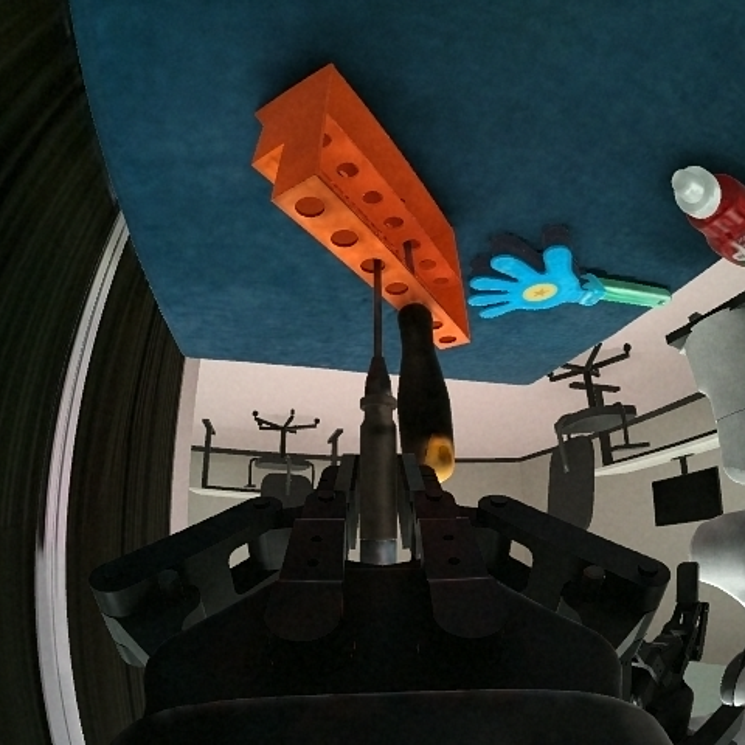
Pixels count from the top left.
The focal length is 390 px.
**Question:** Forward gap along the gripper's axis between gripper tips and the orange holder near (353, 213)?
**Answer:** The orange holder: 2.5cm.

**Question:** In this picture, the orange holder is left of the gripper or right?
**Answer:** For the orange holder, it's left.

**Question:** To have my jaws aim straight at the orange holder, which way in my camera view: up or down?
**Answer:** The gripper should go up.

